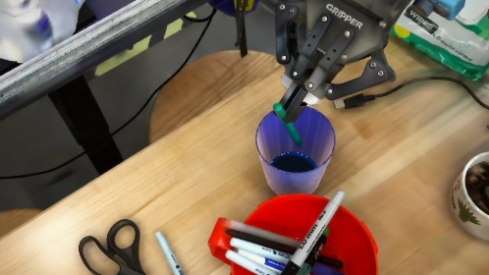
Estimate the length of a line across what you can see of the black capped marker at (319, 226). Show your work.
True span ≈ 8.4 cm
Edges: (295, 263), (343, 191)
Span in pixels = √((343 − 295)² + (263 − 191)²) = 87 px
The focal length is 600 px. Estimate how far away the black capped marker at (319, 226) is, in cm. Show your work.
Depth = focal length × true span / span in pixels = 600 × 8.4 / 87 = 57.9 cm
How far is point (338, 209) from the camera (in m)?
0.596
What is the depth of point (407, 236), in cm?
64.7
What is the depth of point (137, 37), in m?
0.916
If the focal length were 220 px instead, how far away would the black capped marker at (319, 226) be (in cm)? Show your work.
Depth = focal length × true span / span in pixels = 220 × 8.4 / 87 = 21.2 cm
